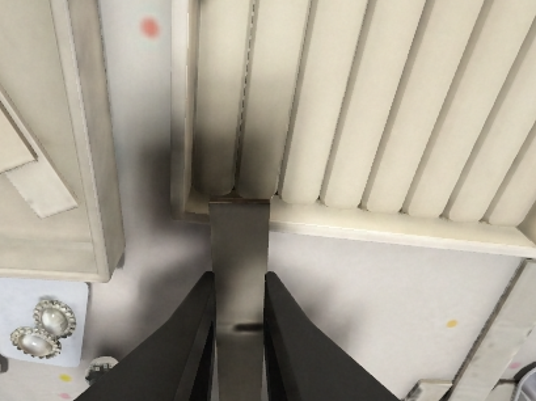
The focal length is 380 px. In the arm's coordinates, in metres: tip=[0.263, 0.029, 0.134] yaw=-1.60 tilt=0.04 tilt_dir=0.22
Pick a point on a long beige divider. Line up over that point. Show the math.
Long beige divider: pixel (41, 172)
Spot straight below the gripper: (241, 221)
Gap right in the image ≈ -0.070 m
Gap up in the image ≈ 0.024 m
Image right, in the arm's axes = (cos(yaw), sin(yaw)) = (cos(-1.60), sin(-1.60)) = (-0.029, -1.000)
Image up, in the arm's axes = (-sin(yaw), cos(yaw)) = (1.000, -0.029)
Move = gap right × image right + gap up × image up = -0.070 × (-0.029, -1.000) + 0.024 × (1.000, -0.029) = (0.026, 0.069) m
Target = tip + move = (0.263, 0.029) + (0.026, 0.069) = (0.289, 0.098) m
Distance to move = √(0.026² + 0.069²) = 0.074 m
Already lined up (within 0.02 m)? 0.074 ≥ 0.02, so no
